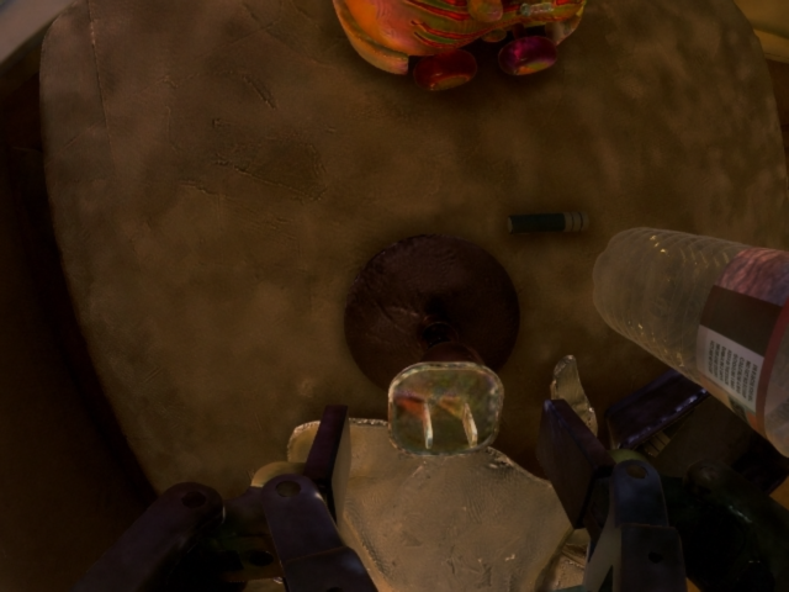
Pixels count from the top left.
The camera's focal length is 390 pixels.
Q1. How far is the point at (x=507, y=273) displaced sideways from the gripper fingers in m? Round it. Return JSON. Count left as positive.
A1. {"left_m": -0.04}

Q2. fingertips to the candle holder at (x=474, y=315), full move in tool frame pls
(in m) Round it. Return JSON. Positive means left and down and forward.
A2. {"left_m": -0.02, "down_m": -0.02, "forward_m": 0.08}

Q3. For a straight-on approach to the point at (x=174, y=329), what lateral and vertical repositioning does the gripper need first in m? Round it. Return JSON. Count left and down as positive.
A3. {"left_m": 0.15, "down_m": 0.00}

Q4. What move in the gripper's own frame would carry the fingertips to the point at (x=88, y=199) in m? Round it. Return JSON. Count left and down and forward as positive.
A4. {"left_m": 0.21, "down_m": -0.09, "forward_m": 0.09}

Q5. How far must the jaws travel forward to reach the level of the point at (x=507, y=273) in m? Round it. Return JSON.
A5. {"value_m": 0.09}

